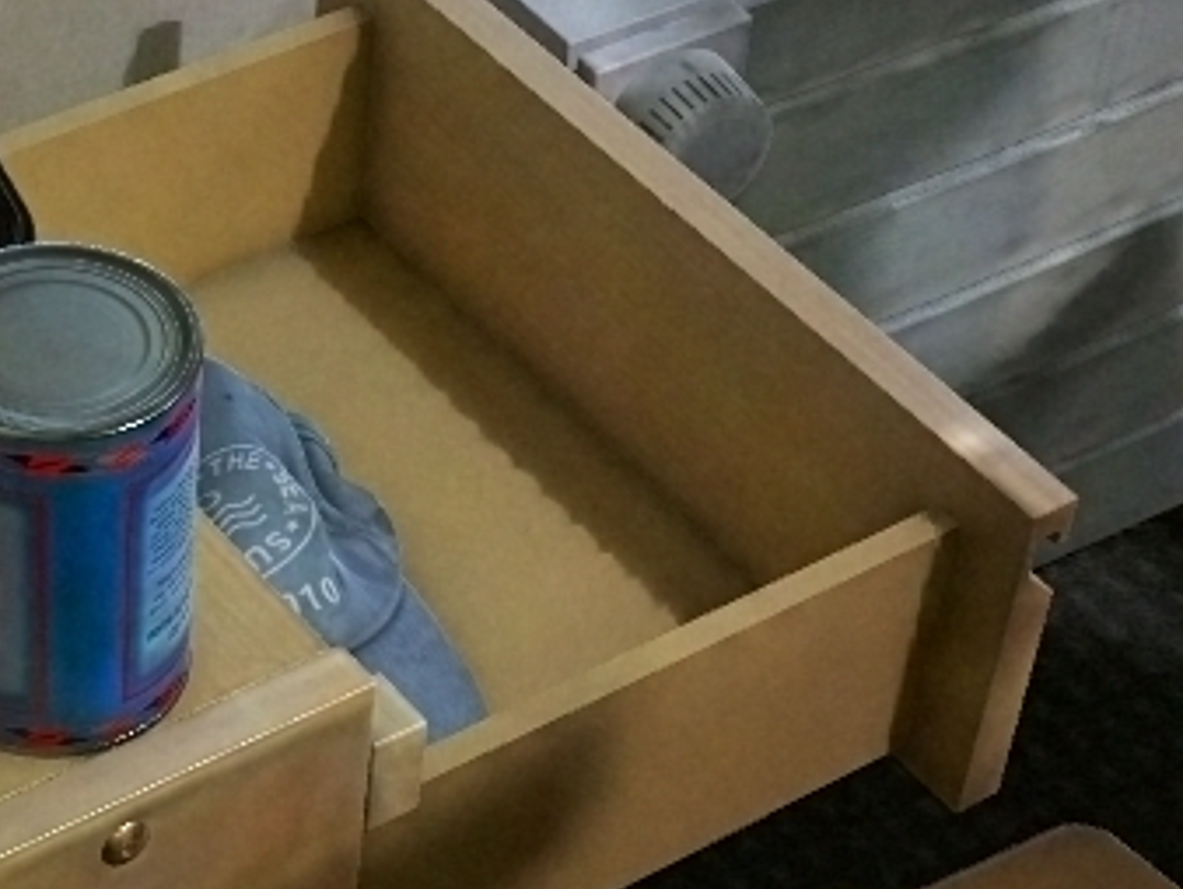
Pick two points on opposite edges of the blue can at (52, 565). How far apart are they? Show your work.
True span ≈ 13.5 cm
Endpoints: (52, 241), (52, 758)
Span in pixels = 758 - 241 = 517 px
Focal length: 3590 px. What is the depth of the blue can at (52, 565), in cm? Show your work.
Distance from the camera = focal length * true span / span in pixels = 3590 * 13.5 / 517 = 93.7 cm
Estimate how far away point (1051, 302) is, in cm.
166.9
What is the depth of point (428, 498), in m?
1.28
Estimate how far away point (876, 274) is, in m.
1.58
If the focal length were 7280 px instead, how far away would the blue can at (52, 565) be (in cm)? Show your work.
Distance from the camera = focal length * true span / span in pixels = 7280 * 13.5 / 517 = 190.1 cm
